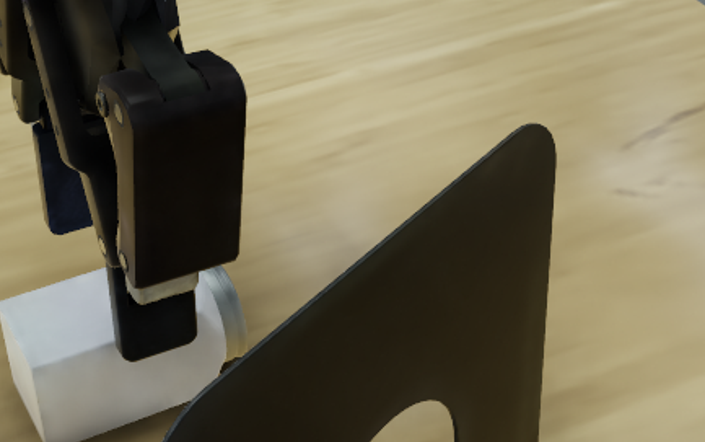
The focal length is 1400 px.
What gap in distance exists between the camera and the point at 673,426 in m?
0.416

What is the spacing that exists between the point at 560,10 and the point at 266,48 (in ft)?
0.433

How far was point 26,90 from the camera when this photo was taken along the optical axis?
15.28 inches

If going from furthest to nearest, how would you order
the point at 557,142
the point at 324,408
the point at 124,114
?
1. the point at 557,142
2. the point at 124,114
3. the point at 324,408

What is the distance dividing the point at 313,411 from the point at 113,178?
0.125 meters

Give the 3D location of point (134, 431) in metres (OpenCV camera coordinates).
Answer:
(-0.065, 0.062, 0.417)

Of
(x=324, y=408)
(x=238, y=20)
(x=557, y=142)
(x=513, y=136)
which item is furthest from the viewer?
(x=238, y=20)

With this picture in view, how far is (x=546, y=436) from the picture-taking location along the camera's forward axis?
414 millimetres

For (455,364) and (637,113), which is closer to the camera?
(455,364)

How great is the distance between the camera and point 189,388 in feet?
1.387

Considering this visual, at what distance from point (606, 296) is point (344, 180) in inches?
4.31

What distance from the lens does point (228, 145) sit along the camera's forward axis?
0.312 metres

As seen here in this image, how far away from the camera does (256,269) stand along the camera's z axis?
476 millimetres

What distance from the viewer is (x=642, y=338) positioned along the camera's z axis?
44.7 centimetres

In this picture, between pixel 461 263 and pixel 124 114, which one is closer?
pixel 461 263

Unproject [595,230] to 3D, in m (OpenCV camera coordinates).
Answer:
(0.085, 0.003, 0.492)

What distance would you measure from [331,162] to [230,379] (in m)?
0.315

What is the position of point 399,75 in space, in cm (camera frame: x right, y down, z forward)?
(1.9, -5.9, 57.5)

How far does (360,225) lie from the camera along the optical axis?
495mm

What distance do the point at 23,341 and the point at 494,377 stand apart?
160 mm

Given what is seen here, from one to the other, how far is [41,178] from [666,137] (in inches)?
9.70

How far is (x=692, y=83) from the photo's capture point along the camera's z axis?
56.8 cm

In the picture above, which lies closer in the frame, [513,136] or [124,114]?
[513,136]
